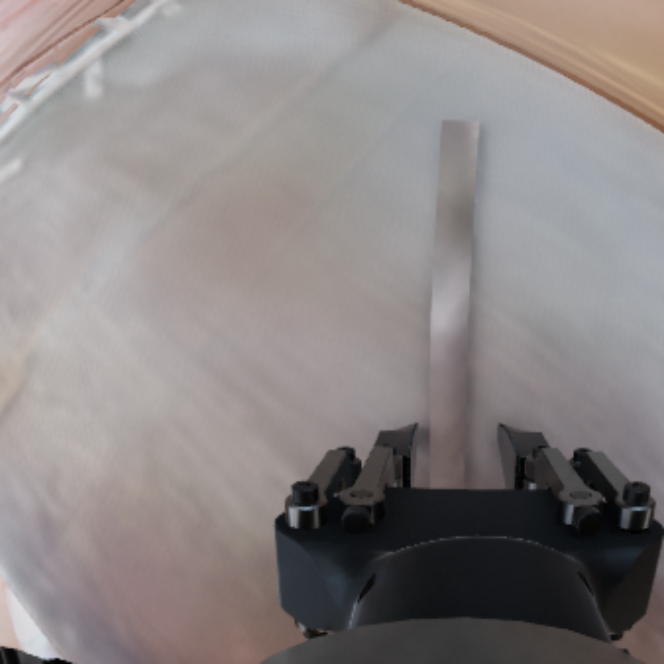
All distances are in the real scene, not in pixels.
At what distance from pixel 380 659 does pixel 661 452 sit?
0.221m

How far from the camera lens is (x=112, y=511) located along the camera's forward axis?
9.93 inches

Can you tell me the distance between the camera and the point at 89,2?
104.9 centimetres

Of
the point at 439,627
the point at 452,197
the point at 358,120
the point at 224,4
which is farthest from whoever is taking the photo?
the point at 224,4

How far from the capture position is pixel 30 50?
1039 millimetres

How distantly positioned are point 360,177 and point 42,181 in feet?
0.684

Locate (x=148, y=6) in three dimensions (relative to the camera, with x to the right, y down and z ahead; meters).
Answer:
(-0.147, -0.242, 0.357)

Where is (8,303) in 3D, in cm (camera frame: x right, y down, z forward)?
(-19.6, -1.4, 29.6)

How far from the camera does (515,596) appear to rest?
7.3 centimetres

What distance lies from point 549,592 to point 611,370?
17.9cm

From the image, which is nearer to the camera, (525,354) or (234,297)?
(525,354)

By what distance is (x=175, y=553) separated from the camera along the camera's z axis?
0.241 m

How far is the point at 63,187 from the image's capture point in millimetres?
312

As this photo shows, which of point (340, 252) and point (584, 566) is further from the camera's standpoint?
point (340, 252)

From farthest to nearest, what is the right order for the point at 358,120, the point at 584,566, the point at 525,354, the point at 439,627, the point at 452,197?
the point at 358,120 > the point at 452,197 > the point at 525,354 > the point at 584,566 > the point at 439,627

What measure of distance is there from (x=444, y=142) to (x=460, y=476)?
0.166 meters

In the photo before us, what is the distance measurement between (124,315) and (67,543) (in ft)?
0.405

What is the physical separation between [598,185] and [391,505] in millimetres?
204

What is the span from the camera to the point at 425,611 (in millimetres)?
74

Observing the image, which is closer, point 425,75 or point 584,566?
point 584,566

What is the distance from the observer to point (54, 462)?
10.43 inches

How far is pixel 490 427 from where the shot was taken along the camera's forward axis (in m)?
0.231

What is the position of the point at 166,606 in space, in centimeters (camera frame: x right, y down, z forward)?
(-8.1, 13.0, 23.6)
